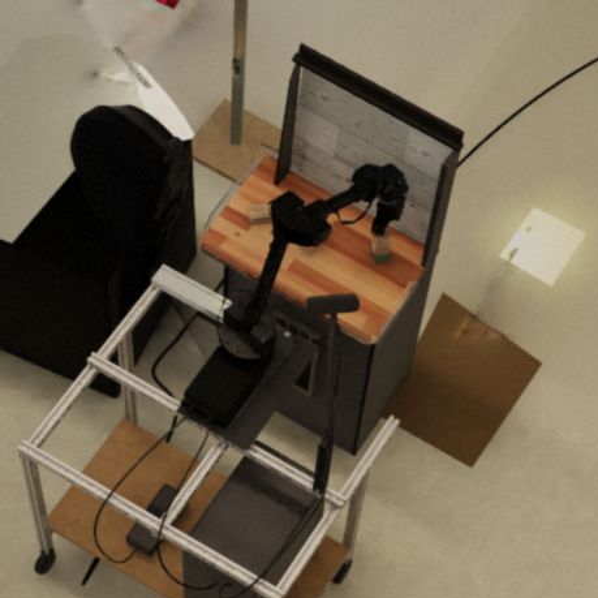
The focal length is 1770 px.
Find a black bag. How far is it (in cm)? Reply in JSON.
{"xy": [107, 146], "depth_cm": 339.1}
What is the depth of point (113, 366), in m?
3.222
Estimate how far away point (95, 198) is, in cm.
343.3
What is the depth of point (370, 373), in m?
3.490
